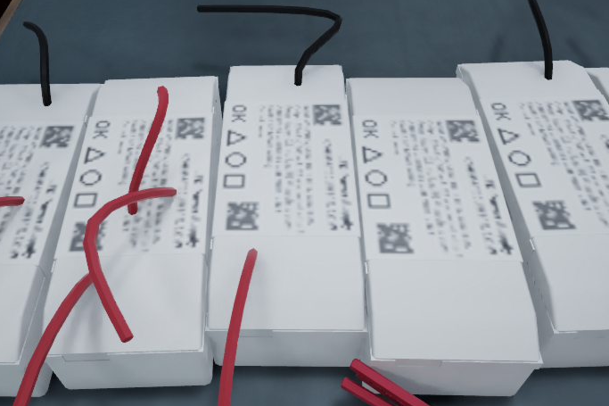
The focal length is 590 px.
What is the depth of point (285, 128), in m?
0.163
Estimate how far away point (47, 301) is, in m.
0.130
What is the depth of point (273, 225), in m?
0.141
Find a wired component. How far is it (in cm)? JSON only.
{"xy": [154, 159], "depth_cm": 15.7}
